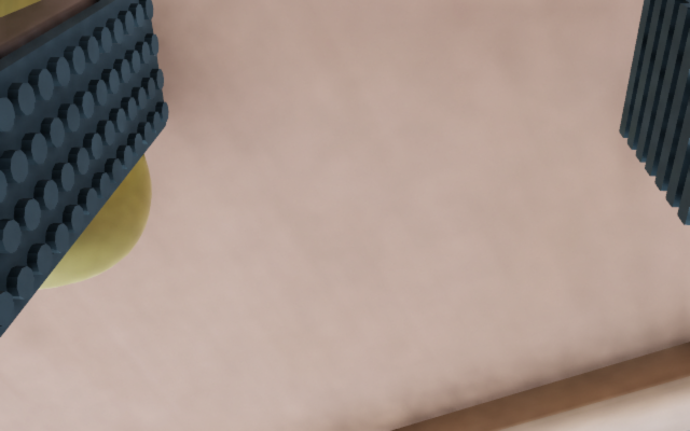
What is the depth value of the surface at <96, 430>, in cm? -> It's 25.7 centimeters away.
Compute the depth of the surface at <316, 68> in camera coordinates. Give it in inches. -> I'd estimate 7.4 inches.
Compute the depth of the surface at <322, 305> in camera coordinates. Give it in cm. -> 22.2 centimeters or so.
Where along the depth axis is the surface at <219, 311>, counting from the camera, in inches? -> I'd say 8.9 inches.
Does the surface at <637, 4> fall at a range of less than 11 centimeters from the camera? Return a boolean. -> False
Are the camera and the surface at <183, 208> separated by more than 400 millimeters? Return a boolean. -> False
